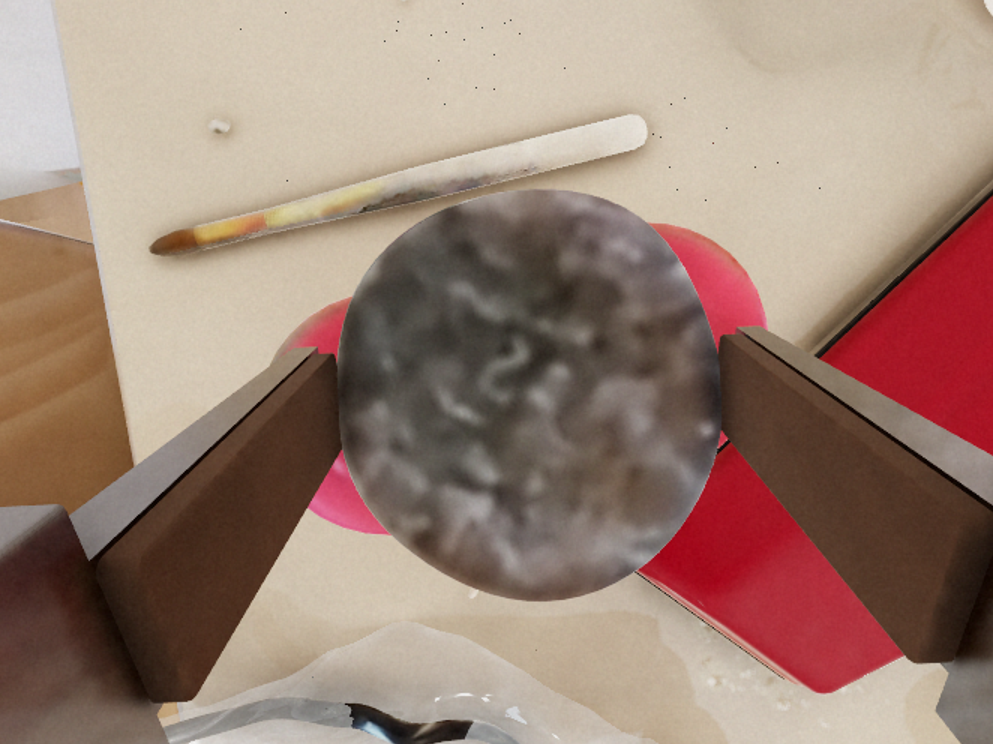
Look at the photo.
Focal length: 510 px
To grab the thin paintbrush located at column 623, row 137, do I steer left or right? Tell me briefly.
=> I'm going with right.
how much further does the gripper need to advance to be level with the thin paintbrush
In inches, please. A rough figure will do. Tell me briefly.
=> 6 inches forward.
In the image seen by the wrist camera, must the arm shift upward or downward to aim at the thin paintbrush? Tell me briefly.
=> Should be up.
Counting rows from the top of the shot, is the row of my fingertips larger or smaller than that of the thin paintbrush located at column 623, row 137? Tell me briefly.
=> The row number is larger for the fingertips.
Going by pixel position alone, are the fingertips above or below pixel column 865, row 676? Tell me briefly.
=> The fingertips appear above pixel column 865, row 676 in the shot.
